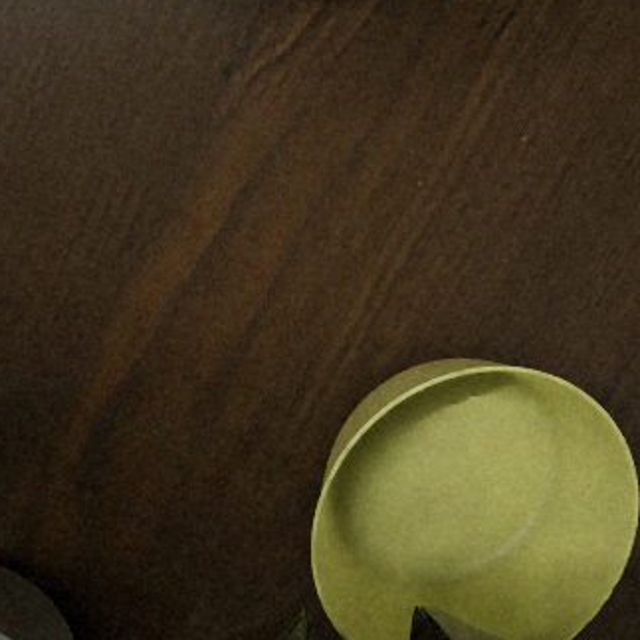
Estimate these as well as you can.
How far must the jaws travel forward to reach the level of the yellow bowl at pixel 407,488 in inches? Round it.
3

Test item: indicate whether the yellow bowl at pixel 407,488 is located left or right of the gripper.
right

